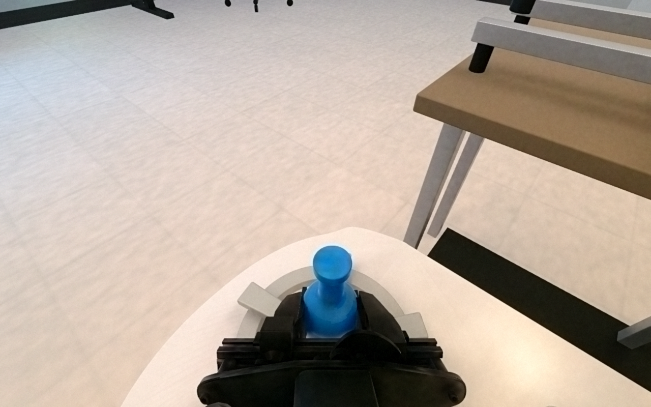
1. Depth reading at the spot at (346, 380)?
~10.1 cm
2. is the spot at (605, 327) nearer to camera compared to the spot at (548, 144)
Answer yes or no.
no
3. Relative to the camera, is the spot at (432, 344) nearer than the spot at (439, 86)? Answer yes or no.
yes
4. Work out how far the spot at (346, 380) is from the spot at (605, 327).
~95.4 cm
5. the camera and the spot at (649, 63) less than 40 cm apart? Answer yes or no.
yes
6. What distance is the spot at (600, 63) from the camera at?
~25.8 cm
